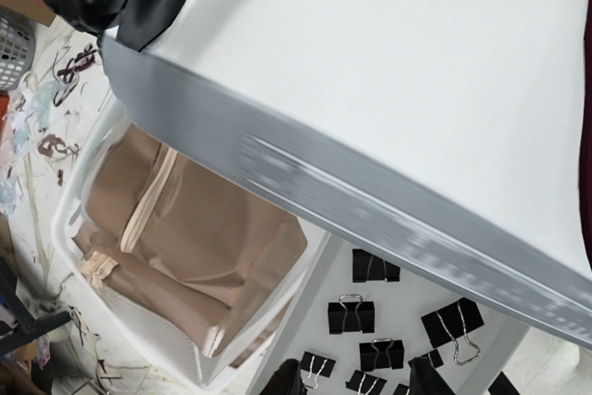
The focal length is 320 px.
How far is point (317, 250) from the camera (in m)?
0.14
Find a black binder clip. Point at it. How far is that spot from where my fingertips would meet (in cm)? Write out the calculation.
Where the fingertips would meet: at (355, 372), depth ≈ 8.7 cm
Black binder clip: at (353, 318), depth ≈ 16.2 cm
Forward = object depth − fingertip depth = 16.2 − 8.7 = 7.5 cm
Right of the fingertips ≈ 0.3 cm
Down from the fingertips ≈ 1.4 cm
Distance = √(forward² + right² + down²) = √(7.5² + 0.3² + 1.4²) = 7.6 cm
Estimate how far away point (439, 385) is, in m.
0.07
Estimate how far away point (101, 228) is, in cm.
24.0
